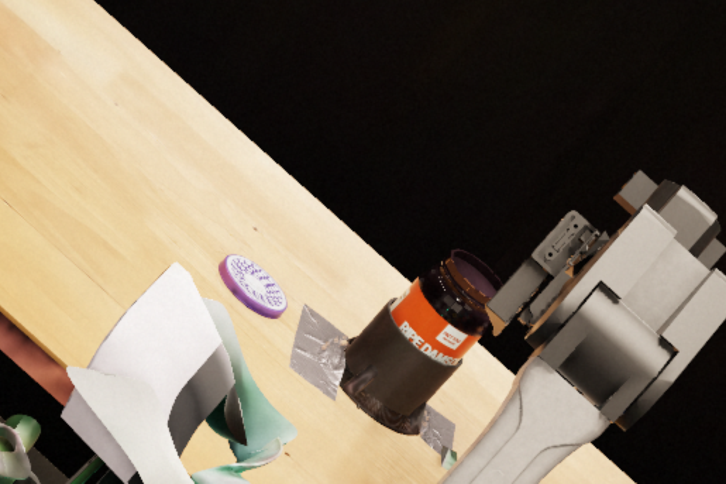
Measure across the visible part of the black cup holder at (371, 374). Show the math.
Real size ≈ 13.6 cm
Edges: (300, 315), (440, 388)
Size in pixels = sqrt((440 - 300)^2 + (388 - 315)^2) = 158 px
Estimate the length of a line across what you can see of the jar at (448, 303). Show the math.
Real size ≈ 7.0 cm
Edges: (420, 275), (481, 336)
Size in pixels = sqrt((481 - 420)^2 + (336 - 275)^2) = 86 px
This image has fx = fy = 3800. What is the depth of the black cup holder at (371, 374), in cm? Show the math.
Depth = focal length * real size / size in pixels = 3800 * 13.6 / 158 = 327.1 cm
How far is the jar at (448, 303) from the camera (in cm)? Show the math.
Depth = focal length * real size / size in pixels = 3800 * 7.0 / 86 = 309.3 cm
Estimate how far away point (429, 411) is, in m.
3.177
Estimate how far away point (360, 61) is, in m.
3.582
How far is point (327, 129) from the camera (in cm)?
360.6
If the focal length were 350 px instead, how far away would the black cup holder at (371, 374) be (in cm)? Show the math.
Depth = focal length * real size / size in pixels = 350 * 13.6 / 158 = 30.1 cm
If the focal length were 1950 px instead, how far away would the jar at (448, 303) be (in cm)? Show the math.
Depth = focal length * real size / size in pixels = 1950 * 7.0 / 86 = 158.7 cm
